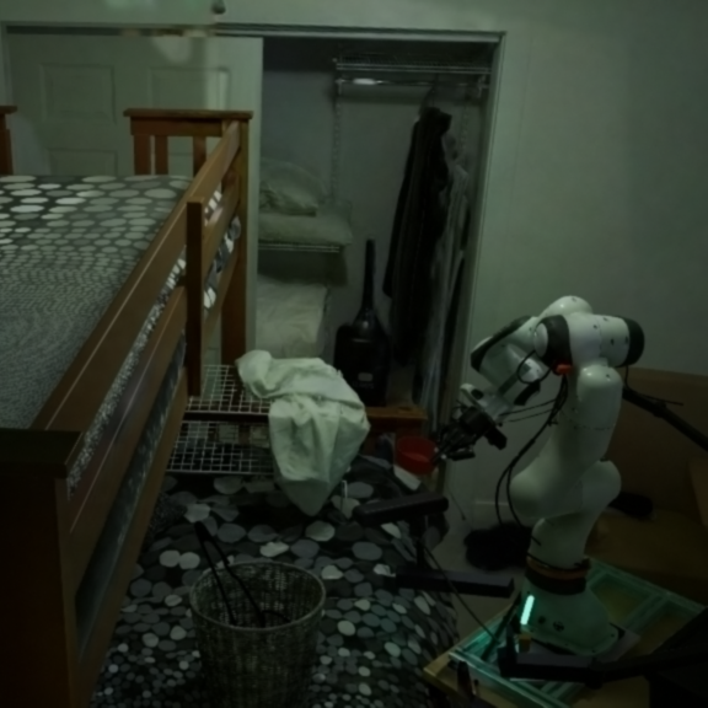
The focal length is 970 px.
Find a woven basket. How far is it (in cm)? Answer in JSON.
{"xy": [214, 655], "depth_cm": 187.8}
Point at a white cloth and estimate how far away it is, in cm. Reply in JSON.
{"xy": [321, 452], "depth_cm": 250.1}
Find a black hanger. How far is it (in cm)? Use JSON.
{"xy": [198, 526], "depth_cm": 199.2}
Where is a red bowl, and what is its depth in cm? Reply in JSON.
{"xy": [417, 451], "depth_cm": 254.5}
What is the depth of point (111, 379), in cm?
116.2
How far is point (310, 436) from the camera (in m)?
2.514
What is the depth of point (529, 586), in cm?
214.5
